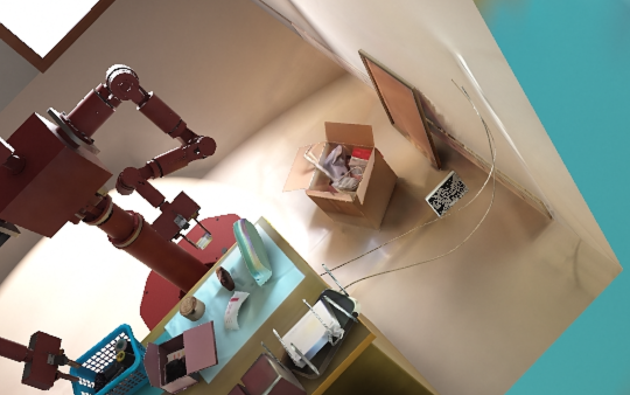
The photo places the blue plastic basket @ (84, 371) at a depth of 2.72 meters.
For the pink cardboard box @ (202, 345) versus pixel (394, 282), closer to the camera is the pink cardboard box @ (202, 345).
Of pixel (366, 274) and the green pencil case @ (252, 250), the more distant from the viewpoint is pixel (366, 274).
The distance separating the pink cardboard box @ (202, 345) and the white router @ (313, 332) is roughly 0.39 meters.
